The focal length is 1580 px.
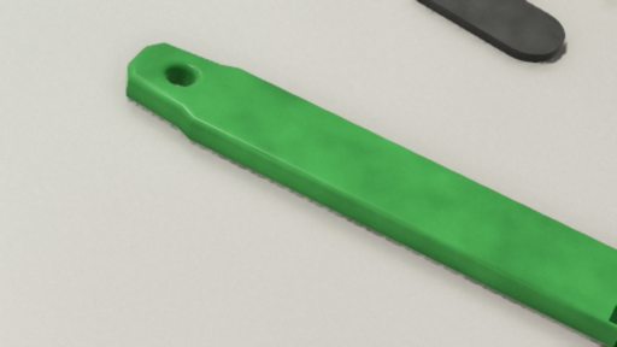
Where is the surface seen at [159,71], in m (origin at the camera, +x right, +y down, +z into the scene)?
(-0.051, -0.035, 0.544)

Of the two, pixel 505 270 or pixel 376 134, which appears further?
pixel 376 134

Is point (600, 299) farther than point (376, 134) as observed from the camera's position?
No

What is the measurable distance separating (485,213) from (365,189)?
41 mm

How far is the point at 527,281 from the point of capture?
19.92 inches

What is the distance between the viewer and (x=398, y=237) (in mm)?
520

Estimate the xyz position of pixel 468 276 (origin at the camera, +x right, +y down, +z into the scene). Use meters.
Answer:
(0.052, 0.034, 0.516)

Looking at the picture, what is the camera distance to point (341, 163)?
1.734 feet

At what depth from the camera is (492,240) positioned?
1.692 ft

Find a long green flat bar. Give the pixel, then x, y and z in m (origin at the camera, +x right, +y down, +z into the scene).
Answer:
(553, 250), at (0.080, 0.025, 0.518)

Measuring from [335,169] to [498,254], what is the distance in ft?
0.200

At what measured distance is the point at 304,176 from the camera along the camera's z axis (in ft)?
1.716

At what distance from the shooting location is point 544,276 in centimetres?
50.8

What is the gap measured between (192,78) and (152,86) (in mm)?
18

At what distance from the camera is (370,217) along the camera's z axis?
1.706 feet

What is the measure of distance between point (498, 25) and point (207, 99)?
133mm

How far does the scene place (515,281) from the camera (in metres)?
0.507
